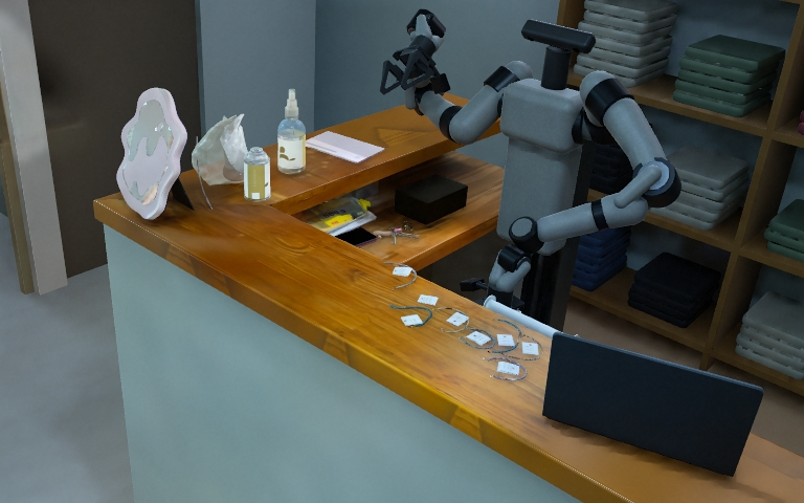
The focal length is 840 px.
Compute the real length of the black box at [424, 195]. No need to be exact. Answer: 0.2 meters
